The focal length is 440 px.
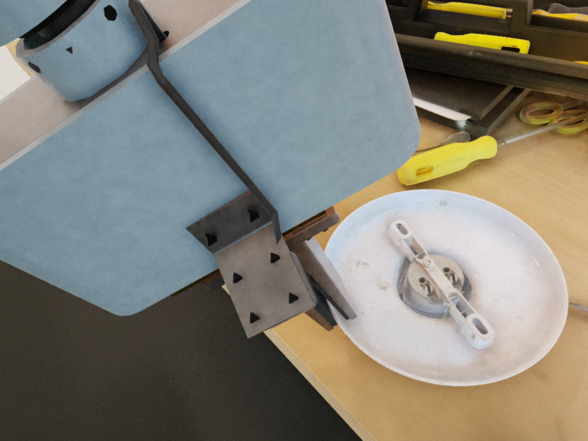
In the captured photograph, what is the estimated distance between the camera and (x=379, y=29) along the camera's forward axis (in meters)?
0.129

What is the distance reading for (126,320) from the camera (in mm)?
1199

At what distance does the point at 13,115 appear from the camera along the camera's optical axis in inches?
5.57

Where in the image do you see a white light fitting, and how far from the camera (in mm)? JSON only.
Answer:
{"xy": [456, 323], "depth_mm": 261}

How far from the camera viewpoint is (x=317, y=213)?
0.172 meters

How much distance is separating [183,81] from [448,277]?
213 mm

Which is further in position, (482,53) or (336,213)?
(482,53)

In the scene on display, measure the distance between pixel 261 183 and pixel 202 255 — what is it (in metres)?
0.040

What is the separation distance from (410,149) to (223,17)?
84mm

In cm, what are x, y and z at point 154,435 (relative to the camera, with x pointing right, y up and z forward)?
(-31.8, -49.0, 98.5)

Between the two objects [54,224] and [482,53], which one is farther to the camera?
[482,53]

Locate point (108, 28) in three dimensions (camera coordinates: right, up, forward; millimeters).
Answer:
(-47, 49, 114)

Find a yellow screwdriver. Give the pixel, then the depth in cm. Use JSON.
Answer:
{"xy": [432, 167], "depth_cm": 38.3}

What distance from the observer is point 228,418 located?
99.5 cm

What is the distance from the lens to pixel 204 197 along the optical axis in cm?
15.0

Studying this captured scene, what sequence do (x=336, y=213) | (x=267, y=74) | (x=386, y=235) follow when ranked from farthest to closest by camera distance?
(x=386, y=235) > (x=336, y=213) > (x=267, y=74)

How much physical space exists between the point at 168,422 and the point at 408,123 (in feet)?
3.395

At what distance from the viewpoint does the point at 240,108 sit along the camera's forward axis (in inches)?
5.10

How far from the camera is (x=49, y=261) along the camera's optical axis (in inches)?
5.96
